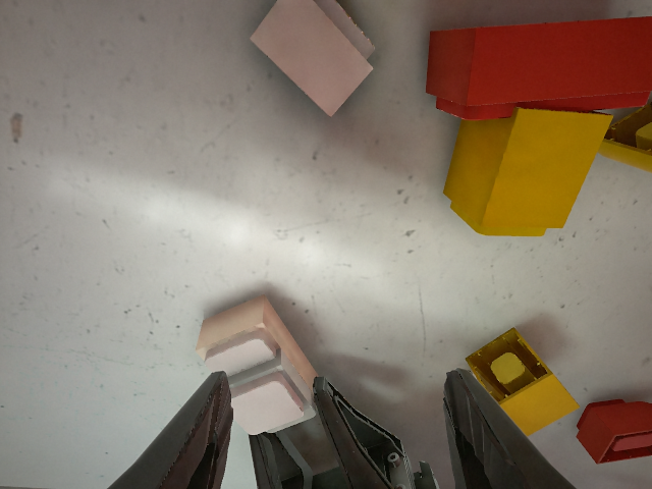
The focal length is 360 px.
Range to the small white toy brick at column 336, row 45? 0.103 m
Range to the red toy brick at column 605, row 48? 0.097 m
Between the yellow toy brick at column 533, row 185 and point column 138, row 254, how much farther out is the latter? 0.029 m
